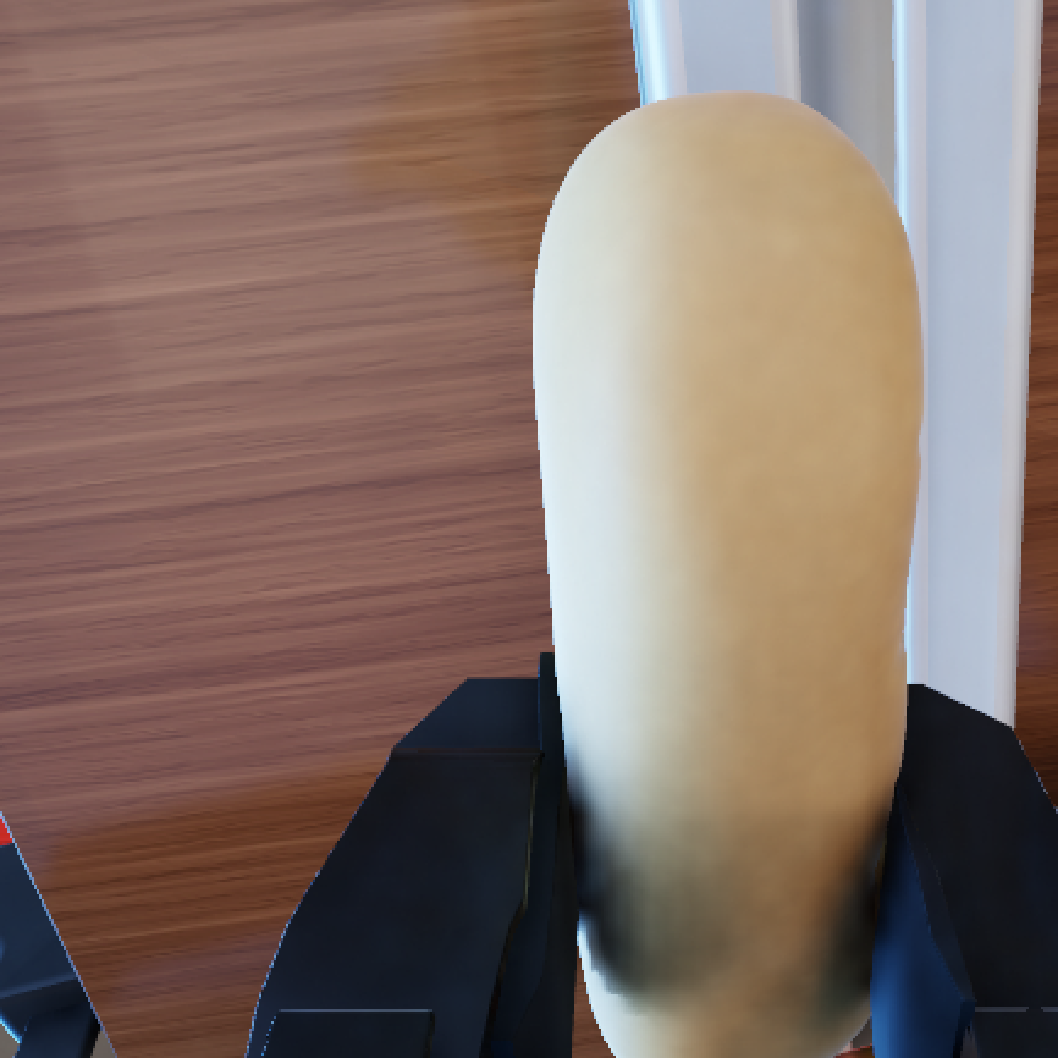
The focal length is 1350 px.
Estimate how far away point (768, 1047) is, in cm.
11.8
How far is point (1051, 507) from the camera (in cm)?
20.9
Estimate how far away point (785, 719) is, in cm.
9.3
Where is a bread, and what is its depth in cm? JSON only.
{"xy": [687, 587], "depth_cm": 8.5}
